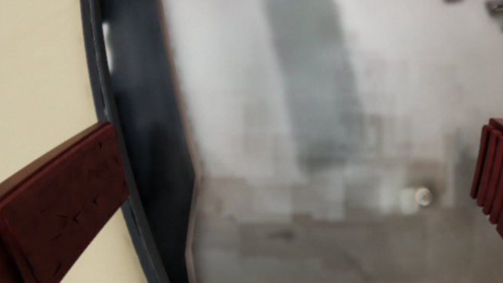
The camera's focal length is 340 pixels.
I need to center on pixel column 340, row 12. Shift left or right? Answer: right
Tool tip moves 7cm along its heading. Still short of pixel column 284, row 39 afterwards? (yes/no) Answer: no
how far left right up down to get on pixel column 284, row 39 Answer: left 0cm; up 3cm
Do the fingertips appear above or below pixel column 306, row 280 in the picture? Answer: above
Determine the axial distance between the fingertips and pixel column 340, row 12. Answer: 4cm
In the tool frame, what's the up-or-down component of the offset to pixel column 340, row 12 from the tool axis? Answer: up 4cm
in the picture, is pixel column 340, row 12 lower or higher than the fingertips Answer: higher
